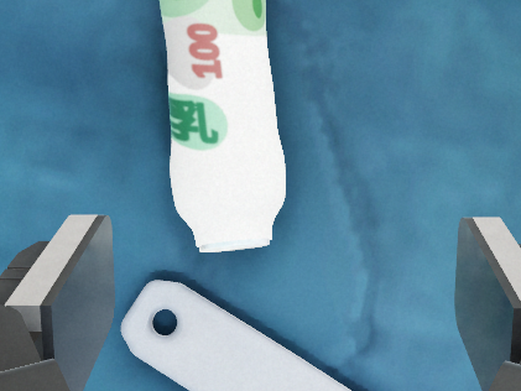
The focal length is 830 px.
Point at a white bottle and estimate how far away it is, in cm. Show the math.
Location: (228, 90)
Edges: (168, 84), (270, 74)
Apparent size = √((270 − 168)² + (84 − 74)²) = 102 px
Actual size ≈ 3.2 cm
Depth = focal length × actual size ÷ apparent size = 830 × 3.2 ÷ 102 = 26.0 cm
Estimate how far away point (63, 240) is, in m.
0.137
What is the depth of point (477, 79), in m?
0.292
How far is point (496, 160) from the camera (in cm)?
28.5
